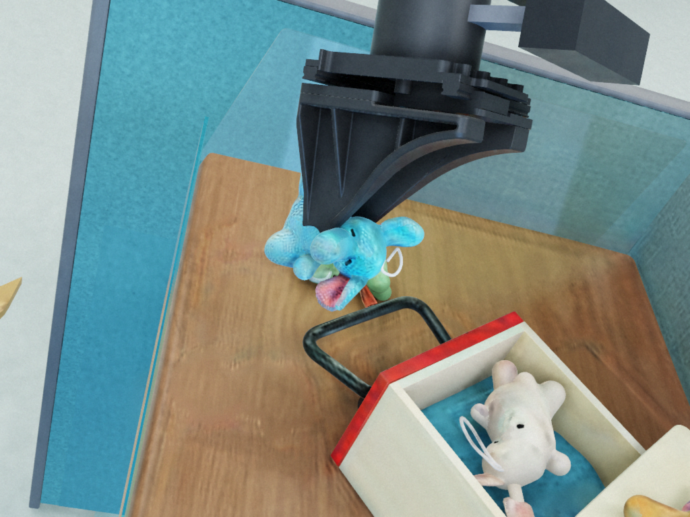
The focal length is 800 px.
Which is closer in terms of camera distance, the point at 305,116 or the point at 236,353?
the point at 305,116

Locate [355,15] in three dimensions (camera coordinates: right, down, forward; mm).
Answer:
(9, -215, 710)

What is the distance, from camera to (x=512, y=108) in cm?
41.2

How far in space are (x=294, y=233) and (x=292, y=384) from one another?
0.368ft

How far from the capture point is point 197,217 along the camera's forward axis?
58.8 centimetres

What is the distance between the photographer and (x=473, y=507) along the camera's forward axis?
1.286 feet

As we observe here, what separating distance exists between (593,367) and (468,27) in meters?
0.318

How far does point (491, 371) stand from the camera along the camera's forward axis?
0.503 metres

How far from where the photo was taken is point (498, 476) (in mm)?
425

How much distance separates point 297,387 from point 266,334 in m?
0.044

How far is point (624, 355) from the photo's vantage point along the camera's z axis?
62.7 centimetres

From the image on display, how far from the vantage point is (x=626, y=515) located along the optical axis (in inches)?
14.75

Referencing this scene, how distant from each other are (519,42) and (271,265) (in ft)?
0.942

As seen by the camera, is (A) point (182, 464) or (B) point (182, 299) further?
(B) point (182, 299)

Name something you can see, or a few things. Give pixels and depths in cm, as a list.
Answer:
- plush bunny toy (519, 427): 43.1 cm
- blue plush toy (364, 261): 43.3 cm

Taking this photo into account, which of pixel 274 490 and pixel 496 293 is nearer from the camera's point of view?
pixel 274 490

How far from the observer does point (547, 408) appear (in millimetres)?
452

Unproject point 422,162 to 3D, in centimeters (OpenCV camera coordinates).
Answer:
(4.2, -5.2, 43.3)
